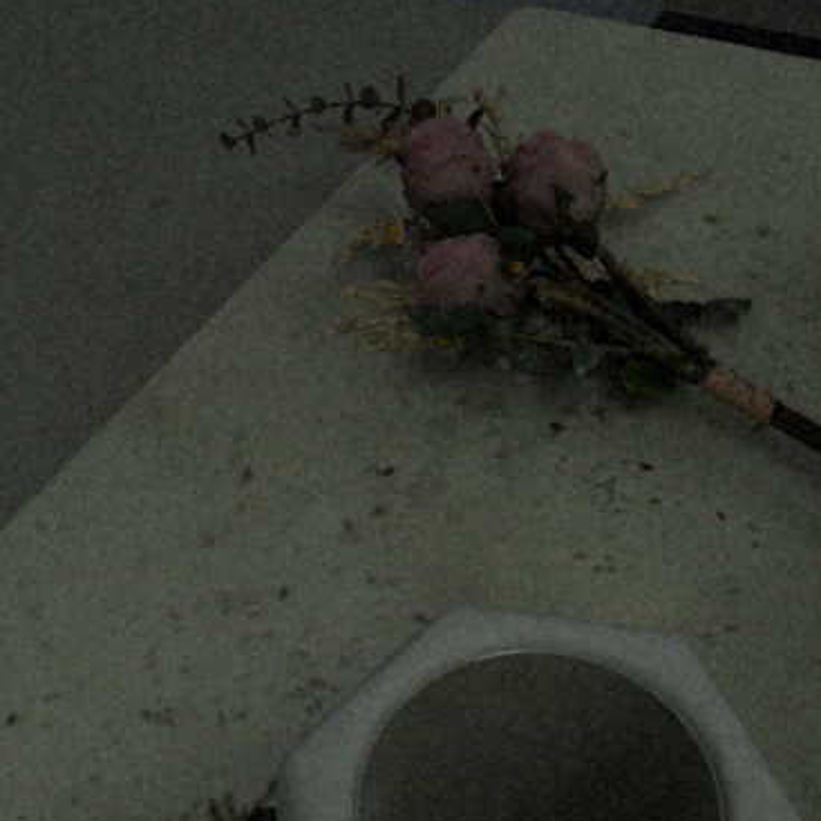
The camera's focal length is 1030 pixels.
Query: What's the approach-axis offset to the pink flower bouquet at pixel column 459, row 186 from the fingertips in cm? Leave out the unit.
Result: 30.4
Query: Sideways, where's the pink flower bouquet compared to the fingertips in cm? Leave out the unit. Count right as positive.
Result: -1.3
